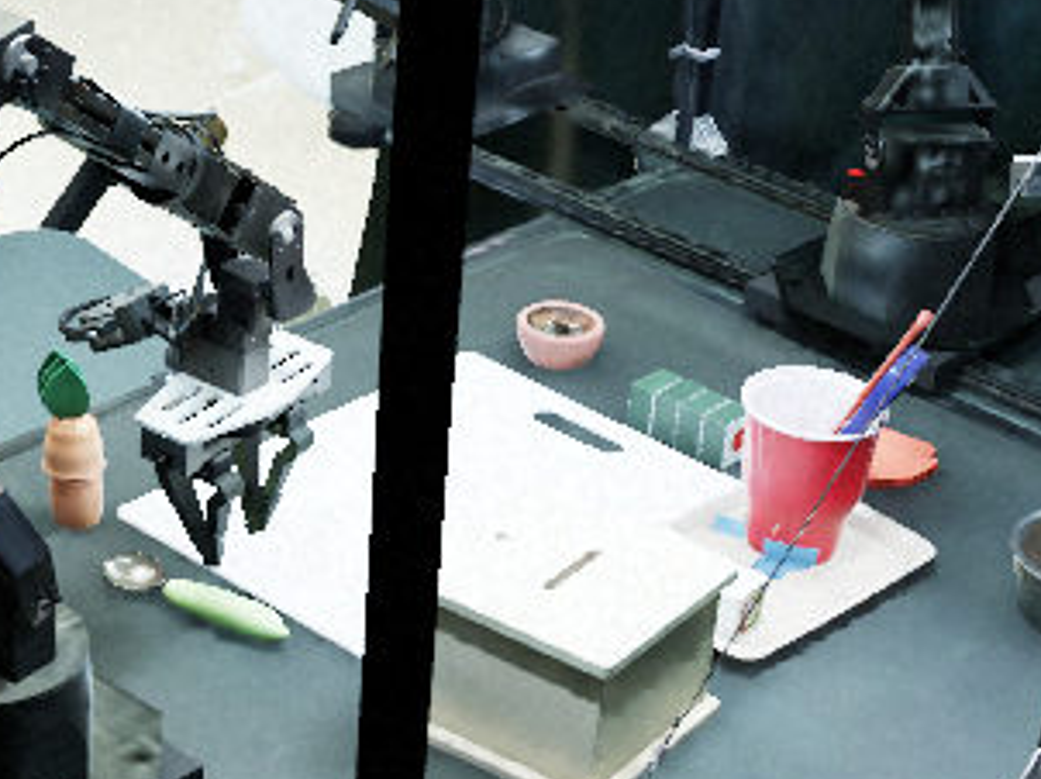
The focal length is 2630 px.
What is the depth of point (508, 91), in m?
2.409
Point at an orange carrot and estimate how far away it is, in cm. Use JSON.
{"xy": [67, 429], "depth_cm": 173.5}
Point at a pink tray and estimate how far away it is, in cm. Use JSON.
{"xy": [787, 615], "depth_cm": 174.2}
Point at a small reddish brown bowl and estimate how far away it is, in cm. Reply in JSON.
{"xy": [556, 336], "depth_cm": 203.3}
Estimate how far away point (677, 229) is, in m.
2.251
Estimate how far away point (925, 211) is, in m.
2.045
